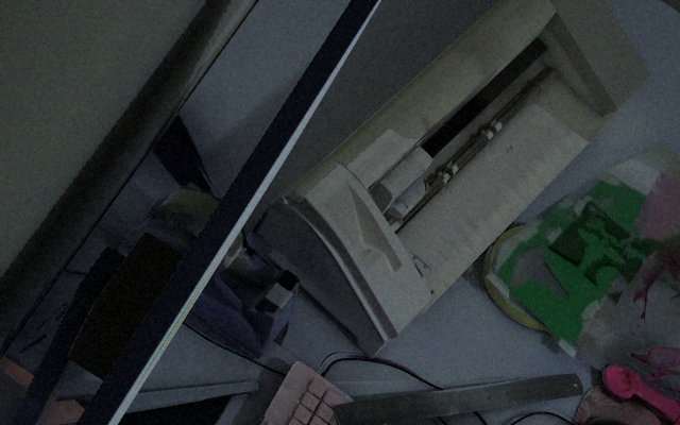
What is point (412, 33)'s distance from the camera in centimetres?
250.8

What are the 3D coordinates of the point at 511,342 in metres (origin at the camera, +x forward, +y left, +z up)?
(2.325, -0.198, -0.150)

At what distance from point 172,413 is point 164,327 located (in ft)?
1.946

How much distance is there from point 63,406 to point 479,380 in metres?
0.494

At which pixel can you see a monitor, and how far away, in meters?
[104,311], 1.759 meters

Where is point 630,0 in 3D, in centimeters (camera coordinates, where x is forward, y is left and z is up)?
(267.4, -38.6, 28.1)

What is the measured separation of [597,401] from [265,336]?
0.418 metres

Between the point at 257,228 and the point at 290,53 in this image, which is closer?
the point at 257,228

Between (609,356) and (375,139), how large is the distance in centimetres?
38.6

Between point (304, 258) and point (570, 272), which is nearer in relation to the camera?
point (304, 258)

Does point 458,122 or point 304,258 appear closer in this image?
point 304,258

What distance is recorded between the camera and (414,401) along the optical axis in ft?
7.278

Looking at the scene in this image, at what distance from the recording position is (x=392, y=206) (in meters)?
2.279

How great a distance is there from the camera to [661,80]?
8.599 feet

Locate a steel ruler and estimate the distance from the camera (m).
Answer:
(517,390), 2.287 m

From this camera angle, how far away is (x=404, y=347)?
226.9cm

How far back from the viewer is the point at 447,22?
8.327ft

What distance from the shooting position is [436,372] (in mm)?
2267

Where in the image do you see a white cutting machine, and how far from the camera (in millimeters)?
(483,139), 2398 millimeters

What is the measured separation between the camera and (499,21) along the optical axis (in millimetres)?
2400
